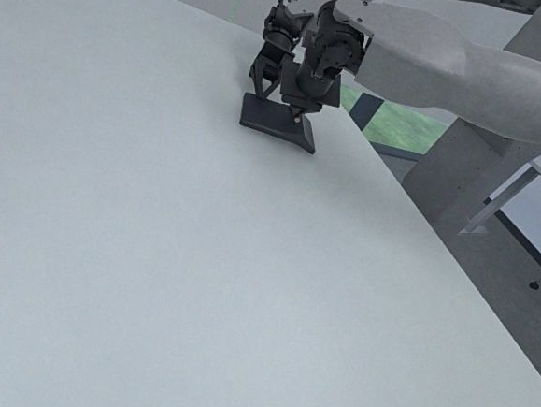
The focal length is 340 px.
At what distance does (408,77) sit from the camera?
39.3 centimetres

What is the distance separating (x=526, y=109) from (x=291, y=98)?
335mm

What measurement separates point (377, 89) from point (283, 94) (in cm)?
15.6

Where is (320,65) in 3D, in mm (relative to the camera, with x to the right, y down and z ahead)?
(72, -186, 440)

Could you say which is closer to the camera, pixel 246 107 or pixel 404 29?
pixel 404 29

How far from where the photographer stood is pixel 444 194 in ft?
3.054

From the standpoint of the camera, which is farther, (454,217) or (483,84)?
(454,217)

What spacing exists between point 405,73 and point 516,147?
597 millimetres

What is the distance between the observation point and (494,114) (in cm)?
38.9

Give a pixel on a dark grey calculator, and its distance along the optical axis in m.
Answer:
[267, 122], 0.624 m

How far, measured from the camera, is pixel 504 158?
2.605 ft

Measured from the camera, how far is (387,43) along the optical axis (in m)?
0.373

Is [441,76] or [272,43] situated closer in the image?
[441,76]

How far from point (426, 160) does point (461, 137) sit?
0.127 meters

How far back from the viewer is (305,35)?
55.6 cm

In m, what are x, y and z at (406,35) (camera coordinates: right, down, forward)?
(0.169, -0.205, 0.376)

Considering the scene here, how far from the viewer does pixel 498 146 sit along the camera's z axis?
78.7 centimetres

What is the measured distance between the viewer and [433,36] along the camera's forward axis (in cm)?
37.8
